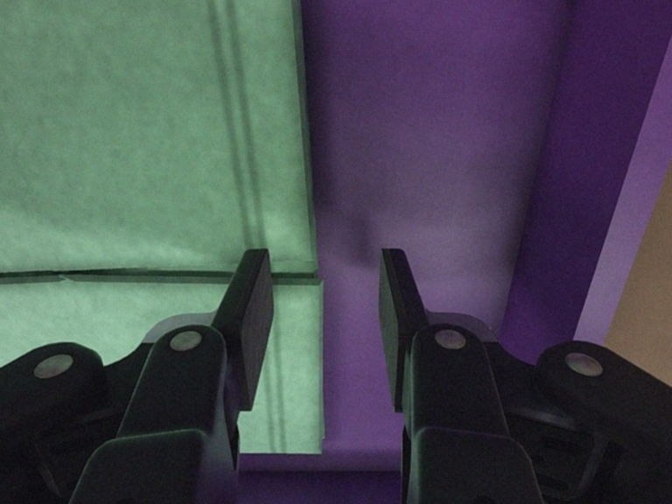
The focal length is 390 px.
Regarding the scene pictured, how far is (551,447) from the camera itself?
0.06 m

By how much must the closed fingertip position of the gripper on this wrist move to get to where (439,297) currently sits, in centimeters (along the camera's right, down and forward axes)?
(3.7, 0.8, 2.0)

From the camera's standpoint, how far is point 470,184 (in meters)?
0.11

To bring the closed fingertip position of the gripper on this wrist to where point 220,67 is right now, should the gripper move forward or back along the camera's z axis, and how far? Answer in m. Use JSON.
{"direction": "back", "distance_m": 0.018}

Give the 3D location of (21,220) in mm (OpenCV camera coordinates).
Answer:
(-88, -9, 110)

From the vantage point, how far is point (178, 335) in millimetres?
65

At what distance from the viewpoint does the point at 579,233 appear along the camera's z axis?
0.302 ft

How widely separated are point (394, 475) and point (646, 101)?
15.9 cm

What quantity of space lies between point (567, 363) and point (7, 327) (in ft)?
0.51

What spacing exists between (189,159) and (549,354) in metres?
0.09

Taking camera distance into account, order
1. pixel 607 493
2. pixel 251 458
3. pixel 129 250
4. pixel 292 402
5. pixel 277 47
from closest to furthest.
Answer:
1. pixel 607 493
2. pixel 277 47
3. pixel 129 250
4. pixel 292 402
5. pixel 251 458

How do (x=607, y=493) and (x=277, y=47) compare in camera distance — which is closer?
(x=607, y=493)

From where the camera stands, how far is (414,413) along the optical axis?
5.2 centimetres

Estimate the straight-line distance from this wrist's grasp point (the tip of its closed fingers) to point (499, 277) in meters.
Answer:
0.06

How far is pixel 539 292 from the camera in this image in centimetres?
11.0

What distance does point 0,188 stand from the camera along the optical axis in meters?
0.11

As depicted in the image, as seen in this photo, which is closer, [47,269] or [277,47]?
[277,47]

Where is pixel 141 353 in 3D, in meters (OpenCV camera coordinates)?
(-0.035, 0.018, 0.070)

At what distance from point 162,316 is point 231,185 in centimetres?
4.9

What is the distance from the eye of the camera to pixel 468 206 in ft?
0.38

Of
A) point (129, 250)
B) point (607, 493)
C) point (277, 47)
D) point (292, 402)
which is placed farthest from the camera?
point (292, 402)

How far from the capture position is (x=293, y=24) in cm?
8.9

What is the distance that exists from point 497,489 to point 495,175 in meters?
0.09

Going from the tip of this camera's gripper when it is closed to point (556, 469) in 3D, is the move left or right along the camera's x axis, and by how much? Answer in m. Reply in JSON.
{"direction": "right", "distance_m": 0.036}

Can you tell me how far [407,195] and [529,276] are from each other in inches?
1.71

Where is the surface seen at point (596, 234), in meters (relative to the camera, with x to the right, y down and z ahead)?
(0.057, -0.004, 0.086)

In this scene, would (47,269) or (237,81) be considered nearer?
(237,81)
